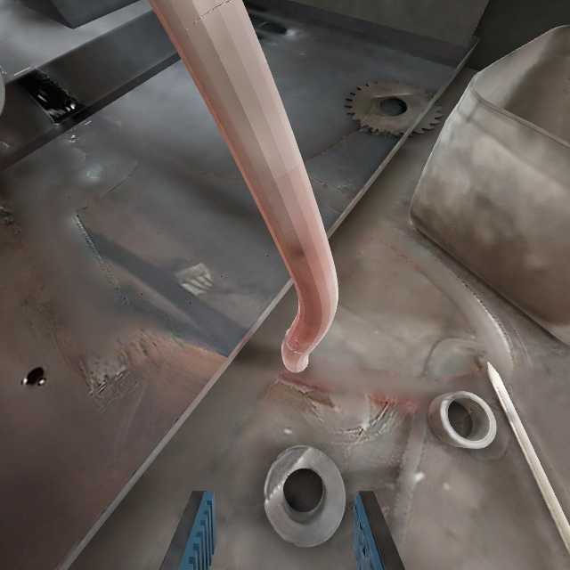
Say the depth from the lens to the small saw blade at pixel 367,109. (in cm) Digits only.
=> 30.9
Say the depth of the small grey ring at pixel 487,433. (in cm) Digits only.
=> 15.7
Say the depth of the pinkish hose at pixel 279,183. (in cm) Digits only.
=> 7.1
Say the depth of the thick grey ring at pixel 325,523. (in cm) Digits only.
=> 13.9
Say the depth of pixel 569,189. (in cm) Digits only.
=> 13.6
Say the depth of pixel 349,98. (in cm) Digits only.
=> 31.9
